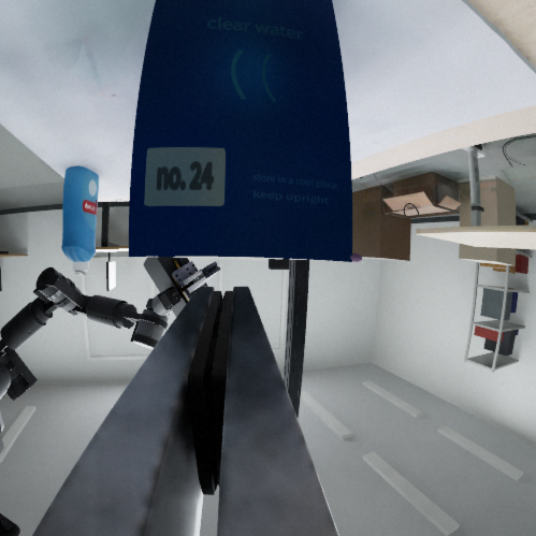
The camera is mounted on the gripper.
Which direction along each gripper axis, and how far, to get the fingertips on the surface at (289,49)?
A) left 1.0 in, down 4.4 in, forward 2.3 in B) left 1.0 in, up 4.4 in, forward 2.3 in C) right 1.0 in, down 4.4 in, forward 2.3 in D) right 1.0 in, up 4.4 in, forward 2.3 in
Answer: D
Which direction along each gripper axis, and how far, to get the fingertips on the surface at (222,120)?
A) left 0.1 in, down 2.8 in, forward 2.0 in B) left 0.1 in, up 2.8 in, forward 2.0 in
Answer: B
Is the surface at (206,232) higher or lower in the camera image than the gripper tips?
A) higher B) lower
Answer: A
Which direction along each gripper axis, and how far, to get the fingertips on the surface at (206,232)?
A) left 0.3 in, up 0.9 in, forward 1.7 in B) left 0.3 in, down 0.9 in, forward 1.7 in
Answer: A
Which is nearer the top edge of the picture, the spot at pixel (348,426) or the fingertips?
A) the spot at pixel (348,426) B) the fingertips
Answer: B
